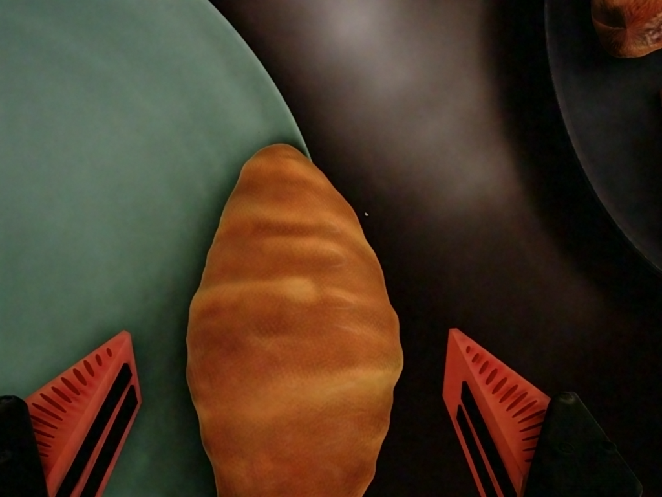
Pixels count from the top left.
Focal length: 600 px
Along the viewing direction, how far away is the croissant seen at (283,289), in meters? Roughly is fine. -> 0.18 m or so.
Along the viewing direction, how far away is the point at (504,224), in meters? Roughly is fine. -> 0.30 m or so.
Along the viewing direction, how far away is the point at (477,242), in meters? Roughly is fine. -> 0.29 m or so.
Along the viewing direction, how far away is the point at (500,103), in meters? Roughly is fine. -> 0.31 m or so.
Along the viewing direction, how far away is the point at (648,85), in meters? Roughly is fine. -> 0.36 m or so.
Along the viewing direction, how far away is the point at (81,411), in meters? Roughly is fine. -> 0.15 m or so.
